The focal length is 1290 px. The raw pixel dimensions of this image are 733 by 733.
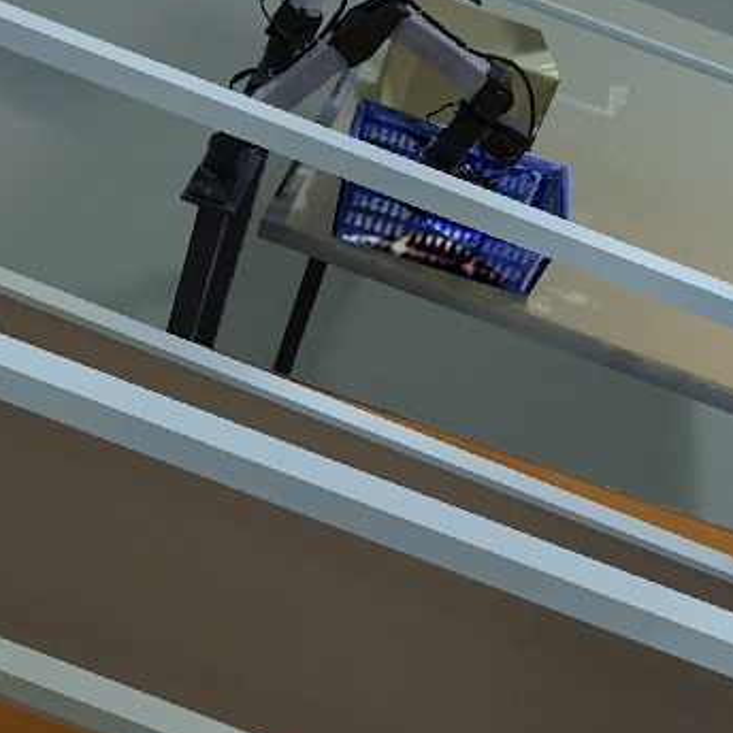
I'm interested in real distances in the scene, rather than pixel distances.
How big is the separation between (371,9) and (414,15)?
0.302 feet

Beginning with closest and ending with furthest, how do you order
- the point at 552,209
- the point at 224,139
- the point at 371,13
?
the point at 371,13 → the point at 224,139 → the point at 552,209

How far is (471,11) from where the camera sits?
269.1 cm

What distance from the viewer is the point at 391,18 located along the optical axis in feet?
6.779

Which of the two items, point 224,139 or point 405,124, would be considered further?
point 405,124

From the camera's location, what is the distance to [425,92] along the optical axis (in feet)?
8.505

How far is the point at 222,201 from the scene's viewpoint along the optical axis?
2232 mm

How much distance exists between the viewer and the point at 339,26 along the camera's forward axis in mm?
2148

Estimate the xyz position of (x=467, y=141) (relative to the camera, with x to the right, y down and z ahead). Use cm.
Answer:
(17.4, -38.7, 221.3)

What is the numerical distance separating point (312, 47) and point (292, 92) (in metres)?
0.084

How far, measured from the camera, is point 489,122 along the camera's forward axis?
2.174 m

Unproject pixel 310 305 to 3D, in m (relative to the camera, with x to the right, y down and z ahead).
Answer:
(-0.108, -0.116, 2.458)

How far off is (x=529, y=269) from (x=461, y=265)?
0.121m

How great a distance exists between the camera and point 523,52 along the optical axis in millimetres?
2605

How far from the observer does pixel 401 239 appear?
228.3 centimetres

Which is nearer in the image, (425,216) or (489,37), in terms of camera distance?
(425,216)

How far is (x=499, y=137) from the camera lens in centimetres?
220.8

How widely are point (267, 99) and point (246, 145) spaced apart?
0.095 meters

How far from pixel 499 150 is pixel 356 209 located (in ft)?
0.878

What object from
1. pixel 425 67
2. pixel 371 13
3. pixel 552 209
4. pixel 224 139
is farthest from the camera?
pixel 425 67

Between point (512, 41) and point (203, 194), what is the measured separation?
79.7 cm

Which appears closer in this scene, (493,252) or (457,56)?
(457,56)

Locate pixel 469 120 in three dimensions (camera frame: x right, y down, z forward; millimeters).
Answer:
(176, -419, 2188)
